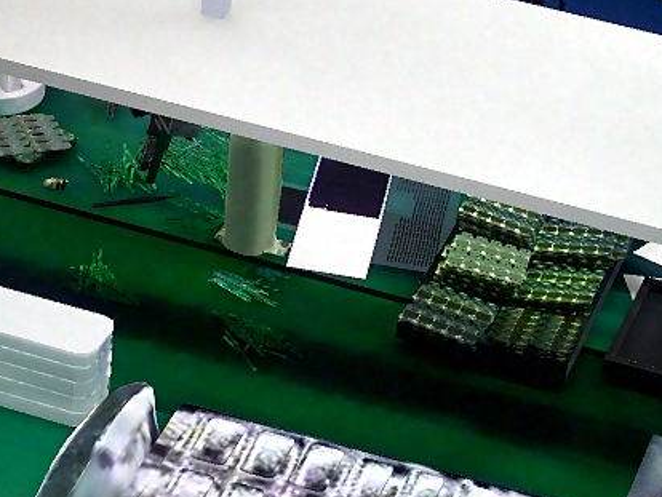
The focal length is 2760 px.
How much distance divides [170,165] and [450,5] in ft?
2.122

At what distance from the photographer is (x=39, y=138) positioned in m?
3.908

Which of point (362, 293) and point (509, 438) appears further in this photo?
point (362, 293)

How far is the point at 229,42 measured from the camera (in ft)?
10.801

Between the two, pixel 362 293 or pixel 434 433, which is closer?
pixel 434 433

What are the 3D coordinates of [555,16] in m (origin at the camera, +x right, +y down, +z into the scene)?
(0.279, -0.288, 3.429)

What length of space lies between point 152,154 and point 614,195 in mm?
930

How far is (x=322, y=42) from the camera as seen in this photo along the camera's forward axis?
3.314 metres

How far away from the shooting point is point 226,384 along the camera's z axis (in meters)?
3.493

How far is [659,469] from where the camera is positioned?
10.736 ft

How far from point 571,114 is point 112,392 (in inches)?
25.69

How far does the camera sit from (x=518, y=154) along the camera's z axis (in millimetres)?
3128

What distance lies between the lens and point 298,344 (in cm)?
358.4

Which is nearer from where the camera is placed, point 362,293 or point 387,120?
point 387,120

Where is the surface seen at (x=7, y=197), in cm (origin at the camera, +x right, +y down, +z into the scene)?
(-44.9, -7.1, 382.6)

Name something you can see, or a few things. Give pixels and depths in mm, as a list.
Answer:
- post [250,222]: 3709 mm
- black white sheet [349,248]: 3772 mm

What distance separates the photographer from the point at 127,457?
3.236m

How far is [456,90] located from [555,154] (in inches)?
6.75
